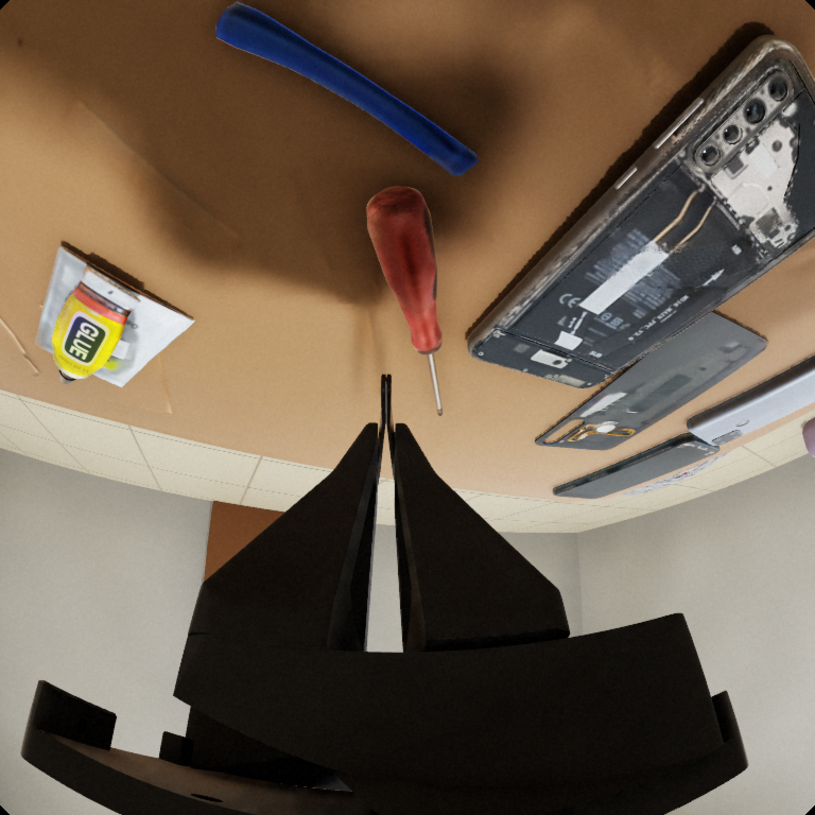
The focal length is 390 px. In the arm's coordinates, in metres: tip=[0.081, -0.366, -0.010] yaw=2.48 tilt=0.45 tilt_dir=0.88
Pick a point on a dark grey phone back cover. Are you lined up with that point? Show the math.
Dark grey phone back cover: at (709, 362)
Where the gripper would land: (391, 307)
Error right in the picture ≈ 0.163 m
Error up in the picture ≈ -0.015 m
Picture right, in the arm's axes = (cos(yaw), sin(yaw)) = (cos(2.48), sin(2.48)) = (-0.789, 0.614)
Picture up, in the arm's axes = (-sin(yaw), cos(yaw)) = (-0.614, -0.789)
Move = error right × picture right + error up × picture up = 0.163 × (-0.789, 0.614) + (-0.015) × (-0.614, -0.789) = (-0.119, 0.112) m
New position = tip + move = (0.081, -0.366) + (-0.119, 0.112) = (-0.038, -0.254) m
Length of the move = √((-0.119)² + 0.112²) = 0.163 m
Lined up (within 0.02 m)? 0.163 ≥ 0.02, so no
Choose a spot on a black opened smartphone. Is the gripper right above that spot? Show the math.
Black opened smartphone: at (659, 262)
Where the gripper would land: (391, 307)
Error right in the picture ≈ 0.085 m
Error up in the picture ≈ 0.044 m
Picture right, in the arm's axes = (cos(yaw), sin(yaw)) = (cos(2.48), sin(2.48)) = (-0.789, 0.614)
Picture up, in the arm's axes = (-sin(yaw), cos(yaw)) = (-0.614, -0.789)
Move = error right × picture right + error up × picture up = 0.085 × (-0.789, 0.614) + 0.044 × (-0.614, -0.789) = (-0.094, 0.017) m
New position = tip + move = (0.081, -0.366) + (-0.094, 0.017) = (-0.013, -0.349) m
Length of the move = √((-0.094)² + 0.017²) = 0.096 m
Lined up (within 0.02 m)? 0.096 ≥ 0.02, so no
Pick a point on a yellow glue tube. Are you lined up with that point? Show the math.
Yellow glue tube: at (85, 324)
Where the gripper would land: (391, 307)
Error right in the picture ≈ -0.131 m
Error up in the picture ≈ 0.010 m (measured in the arm's xy plane; from this camera angle, the point appears below the landing spot)
Picture right, in the arm's axes = (cos(yaw), sin(yaw)) = (cos(2.48), sin(2.48)) = (-0.789, 0.614)
Picture up, in the arm's axes = (-sin(yaw), cos(yaw)) = (-0.614, -0.789)
Move = error right × picture right + error up × picture up = -0.131 × (-0.789, 0.614) + 0.010 × (-0.614, -0.789) = (0.097, -0.088) m
New position = tip + move = (0.081, -0.366) + (0.097, -0.088) = (0.178, -0.454) m
Length of the move = √(0.097² + (-0.088)²) = 0.131 m
Lined up (within 0.02 m)? 0.131 ≥ 0.02, so no
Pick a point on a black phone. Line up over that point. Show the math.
Black phone: at (649, 460)
Where the gripper would land: (391, 307)
Error right in the picture ≈ 0.213 m
Error up in the picture ≈ -0.152 m
Picture right, in the arm's axes = (cos(yaw), sin(yaw)) = (cos(2.48), sin(2.48)) = (-0.789, 0.614)
Picture up, in the arm's axes = (-sin(yaw), cos(yaw)) = (-0.614, -0.789)
Move = error right × picture right + error up × picture up = 0.213 × (-0.789, 0.614) + (-0.152) × (-0.614, -0.789) = (-0.075, 0.251) m
New position = tip + move = (0.081, -0.366) + (-0.075, 0.251) = (0.006, -0.115) m
Length of the move = √((-0.075)² + 0.251²) = 0.262 m
Lined up already (within 0.02 m)? 0.262 ≥ 0.02, so no
